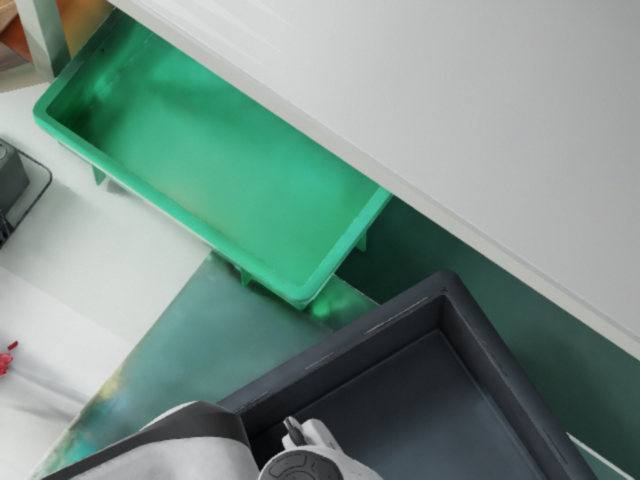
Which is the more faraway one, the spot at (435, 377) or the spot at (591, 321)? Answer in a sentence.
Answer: Looking at the spot at (435, 377) and the spot at (591, 321), the one further back is the spot at (435, 377).
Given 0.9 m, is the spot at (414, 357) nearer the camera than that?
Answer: Nope
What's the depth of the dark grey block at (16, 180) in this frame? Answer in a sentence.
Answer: In camera coordinates, the dark grey block at (16, 180) has a depth of 2.28 m.
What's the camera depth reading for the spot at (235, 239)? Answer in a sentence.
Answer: Seen from the camera, the spot at (235, 239) lies at a depth of 2.29 m.
